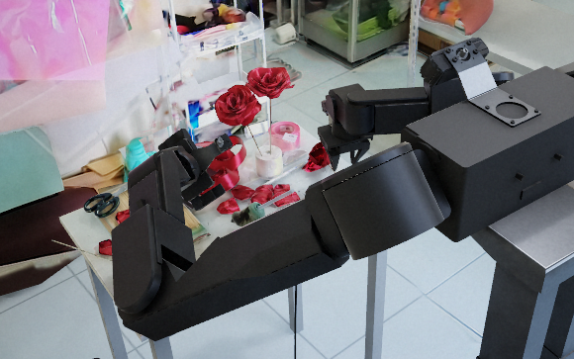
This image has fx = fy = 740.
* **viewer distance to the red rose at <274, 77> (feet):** 5
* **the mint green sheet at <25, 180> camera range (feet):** 8
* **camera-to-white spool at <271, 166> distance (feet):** 5
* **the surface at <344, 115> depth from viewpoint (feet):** 5
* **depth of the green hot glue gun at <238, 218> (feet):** 5
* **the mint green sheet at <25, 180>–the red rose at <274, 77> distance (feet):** 4
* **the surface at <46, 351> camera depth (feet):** 7
